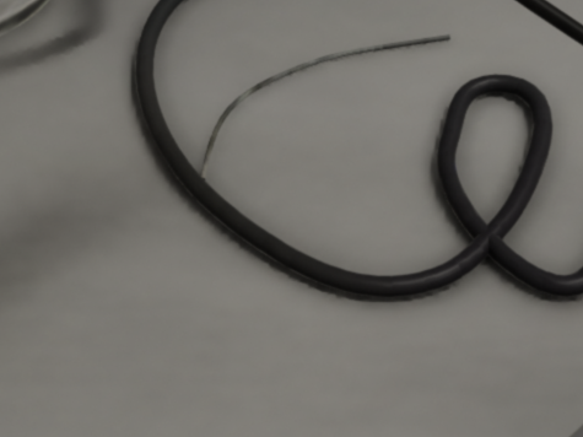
Depth reading at pixel <311, 82>? (Unit: centimetres) No need to be exact. 77
Range to pixel <226, 184>? (Unit: centimetres) No need to be exact. 72
What's the camera depth reading for pixel <514, 135>? (Unit: centimetres) No need to be exact. 74
Pixel <167, 363> is how far from the camera? (Unit: centimetres) No need to be exact. 65
need distance pixel <486, 128> to pixel <167, 363>
(Unit: centimetres) No need to be exact. 20
Camera-to-pixel <486, 128> range? (Unit: centimetres) No need to be exact. 74
Is distance camera to pixel <303, 268> smaller than 130 centimetres? Reply YES or NO. YES
